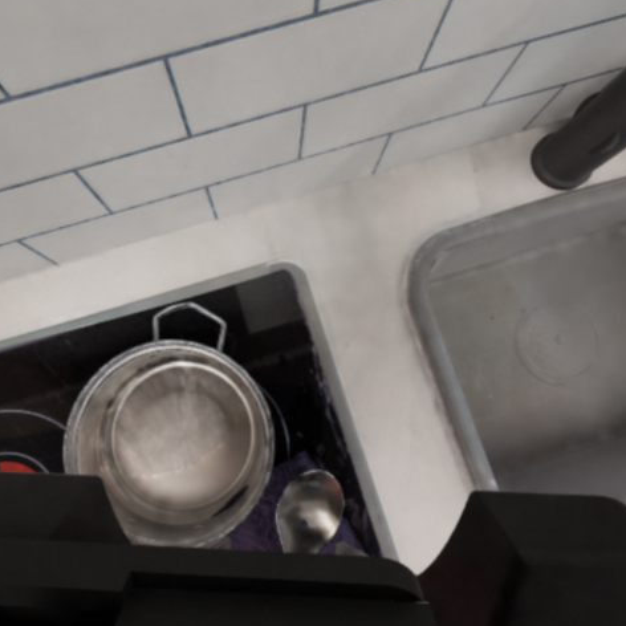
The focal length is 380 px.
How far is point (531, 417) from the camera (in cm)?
27.5
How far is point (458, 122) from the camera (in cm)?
20.5
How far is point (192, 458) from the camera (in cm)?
20.6
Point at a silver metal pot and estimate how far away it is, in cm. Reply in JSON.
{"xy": [146, 409], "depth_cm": 20.9}
